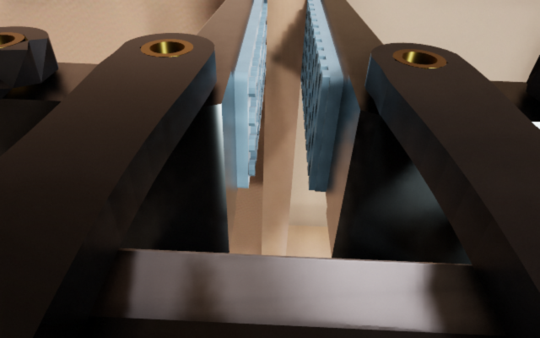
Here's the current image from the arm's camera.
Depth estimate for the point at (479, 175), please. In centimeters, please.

2.6 cm

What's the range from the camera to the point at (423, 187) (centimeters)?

4.8 cm

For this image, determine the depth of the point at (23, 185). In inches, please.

0.9 in

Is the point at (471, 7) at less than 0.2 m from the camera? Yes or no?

yes

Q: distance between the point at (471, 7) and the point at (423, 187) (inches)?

4.2 in

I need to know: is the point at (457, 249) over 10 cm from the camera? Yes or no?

no

